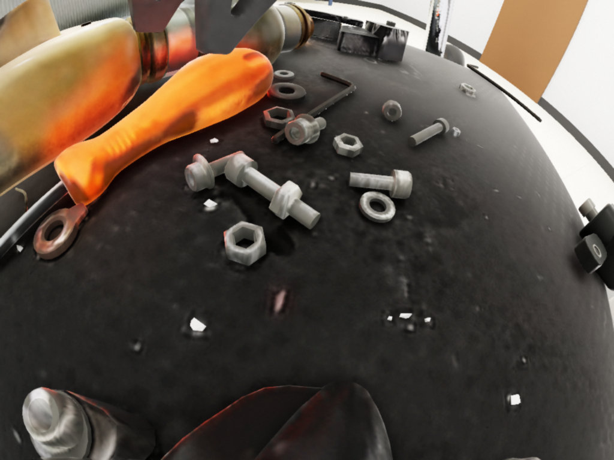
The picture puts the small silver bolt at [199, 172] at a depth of 7.9 centimeters.
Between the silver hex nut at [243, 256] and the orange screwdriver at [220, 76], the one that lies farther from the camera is the orange screwdriver.
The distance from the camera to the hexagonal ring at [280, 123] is 10.8 centimeters.
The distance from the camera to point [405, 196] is 9.2 centimeters.
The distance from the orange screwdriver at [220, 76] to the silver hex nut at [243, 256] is 7.5 centimeters.
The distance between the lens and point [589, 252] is 8.0 centimeters.
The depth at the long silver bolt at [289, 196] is 7.6 centimeters.
